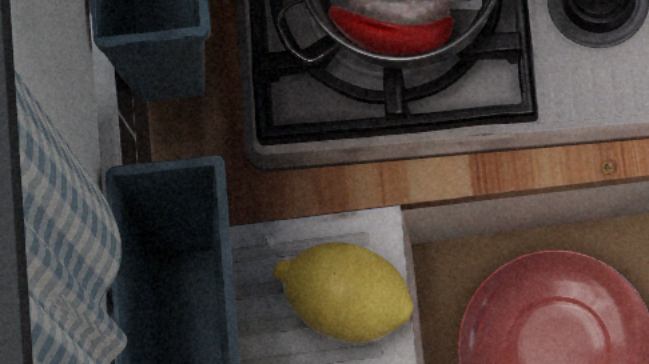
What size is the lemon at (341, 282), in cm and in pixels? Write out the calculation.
Actual size ≈ 5.1 cm
Opposite edges: (320, 244), (373, 341)
Size in pixels = √((373 - 320)² + (341 - 244)²) = 111 px
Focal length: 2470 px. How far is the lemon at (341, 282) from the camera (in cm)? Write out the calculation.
Depth = focal length × actual size / size in pixels = 2470 × 5.1 / 111 = 113.5 cm
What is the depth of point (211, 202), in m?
1.07
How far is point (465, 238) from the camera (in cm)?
126.9
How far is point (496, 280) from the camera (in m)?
1.25
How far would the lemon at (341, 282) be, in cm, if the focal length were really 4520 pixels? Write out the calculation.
Depth = focal length × actual size / size in pixels = 4520 × 5.1 / 111 = 207.7 cm
